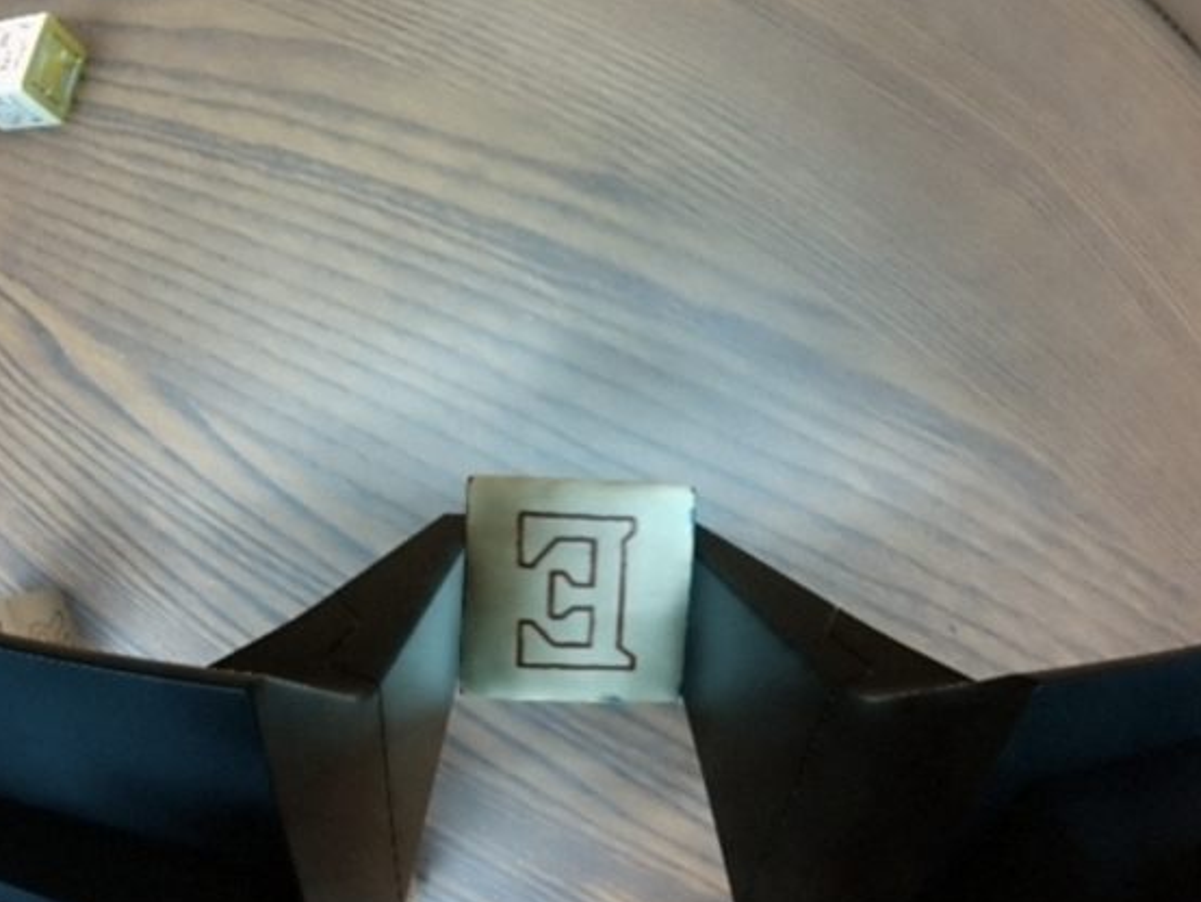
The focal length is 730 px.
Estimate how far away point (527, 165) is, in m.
0.202
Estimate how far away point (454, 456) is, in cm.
19.9
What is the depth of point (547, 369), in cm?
19.9
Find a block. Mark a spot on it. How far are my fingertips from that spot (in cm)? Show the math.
Where the fingertips would meet: pixel (556, 550), depth ≈ 11.0 cm
Block: pixel (618, 614), depth ≈ 9.2 cm
Forward = object depth − fingertip depth = 9.2 − 11.0 = -1.8 cm
Right of the fingertips ≈ 0.7 cm
Down from the fingertips ≈ 0.6 cm
Distance = √(forward² + right² + down²) = √((-1.8)² + 0.7² + 0.6²) = 2.0 cm
